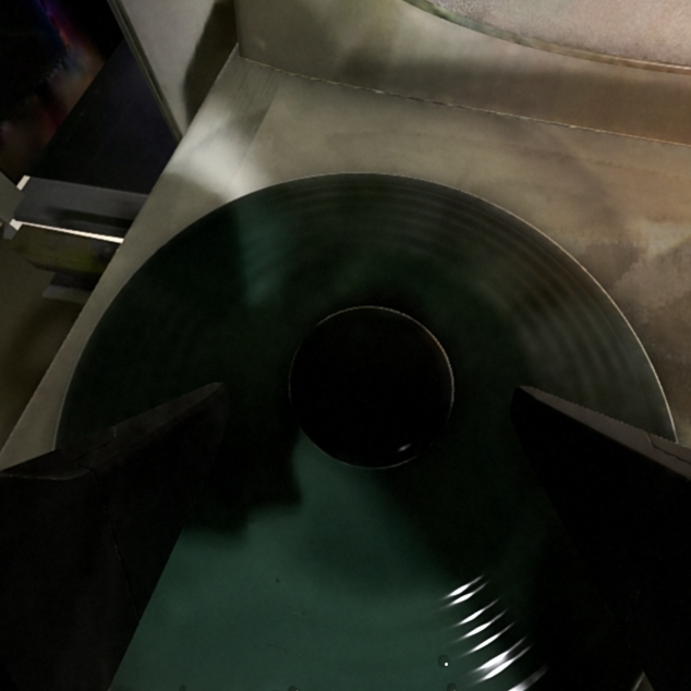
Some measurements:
depth at point (159, 360): 14.3 cm
estimated 3D distance, point (450, 536) to point (159, 360): 12.4 cm
depth separation point (450, 536) to point (22, 340): 101.0 cm
